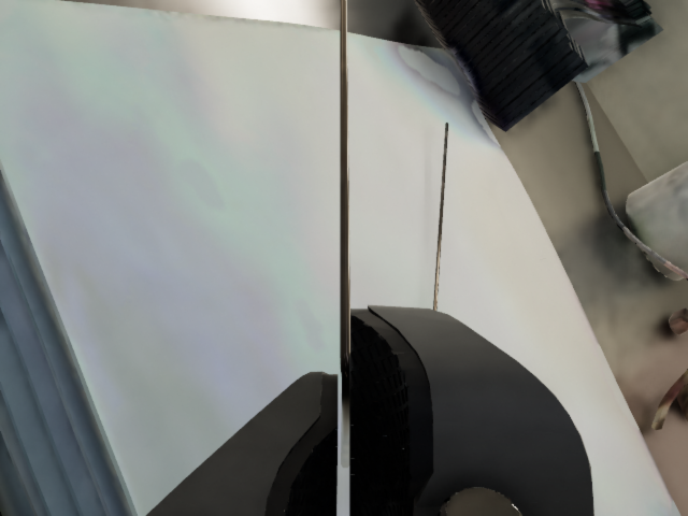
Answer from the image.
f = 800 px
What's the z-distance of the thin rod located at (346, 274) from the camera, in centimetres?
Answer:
Somewhere near 13.4 centimetres.
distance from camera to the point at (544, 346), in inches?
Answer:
About 16.3 inches.
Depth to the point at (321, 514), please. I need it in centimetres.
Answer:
Looks like 11.5 centimetres.
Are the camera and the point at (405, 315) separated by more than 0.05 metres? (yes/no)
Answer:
Yes
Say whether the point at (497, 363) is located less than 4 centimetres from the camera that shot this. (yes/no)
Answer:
No
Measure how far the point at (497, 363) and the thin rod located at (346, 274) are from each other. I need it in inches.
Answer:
Close to 1.8 inches.
